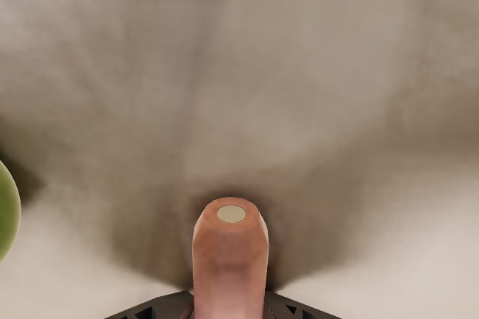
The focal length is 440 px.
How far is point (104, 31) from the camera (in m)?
0.08
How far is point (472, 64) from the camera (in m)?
0.09
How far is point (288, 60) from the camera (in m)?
0.09
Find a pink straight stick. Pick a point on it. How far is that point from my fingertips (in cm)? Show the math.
Where the fingertips would meet: pixel (228, 307), depth ≈ 12.2 cm
Pink straight stick: pixel (232, 256), depth ≈ 9.3 cm
Forward = object depth - fingertip depth = 9.3 - 12.2 = -2.9 cm
Right of the fingertips ≈ 0.1 cm
Down from the fingertips ≈ -1.9 cm
Straight-line distance = √(forward² + right² + down²) = √((-2.9)² + 0.1² + (-1.9)²) = 3.5 cm
